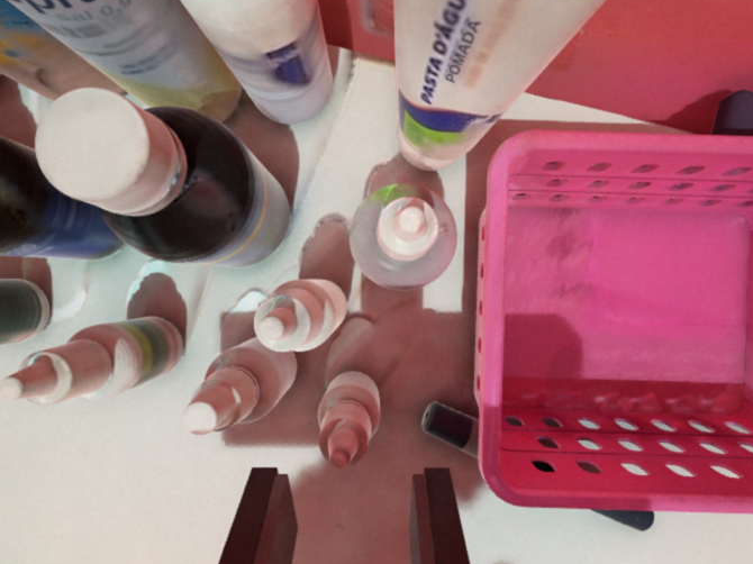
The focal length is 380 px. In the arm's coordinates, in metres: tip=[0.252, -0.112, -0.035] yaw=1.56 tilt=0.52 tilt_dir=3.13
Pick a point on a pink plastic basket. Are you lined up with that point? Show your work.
Pink plastic basket: at (634, 338)
Where the gripper would land: (356, 459)
Gap right in the picture: about 0.131 m
Gap up in the picture: about 0.034 m
Picture right, in the arm's axes = (cos(yaw), sin(yaw)) = (cos(1.56), sin(1.56)) = (0.011, 1.000)
Picture up, in the arm's axes = (-sin(yaw), cos(yaw)) = (-1.000, 0.011)
Move = gap right * picture right + gap up * picture up = 0.131 * (0.011, 1.000) + 0.034 * (-1.000, 0.011) = (-0.033, 0.131) m
Target = tip + move = (0.252, -0.112) + (-0.033, 0.131) = (0.219, 0.019) m
Distance to move = sqrt((-0.033)^2 + 0.131^2) = 0.135 m
Lined up (within 0.02 m)? 0.135 >= 0.02, so no
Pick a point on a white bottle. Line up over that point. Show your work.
White bottle: at (234, 15)
Where the gripper would land: (356, 459)
Gap right in the picture: about -0.033 m
Gap up in the picture: about 0.137 m
Picture right, in the arm's axes = (cos(yaw), sin(yaw)) = (cos(1.56), sin(1.56)) = (0.011, 1.000)
Picture up, in the arm's axes = (-sin(yaw), cos(yaw)) = (-1.000, 0.011)
Move = gap right * picture right + gap up * picture up = -0.033 * (0.011, 1.000) + 0.137 * (-1.000, 0.011) = (-0.137, -0.031) m
Target = tip + move = (0.252, -0.112) + (-0.137, -0.031) = (0.115, -0.143) m
Distance to move = sqrt((-0.137)^2 + (-0.031)^2) = 0.140 m
Lined up to begin with (within 0.02 m)? 0.140 >= 0.02, so no
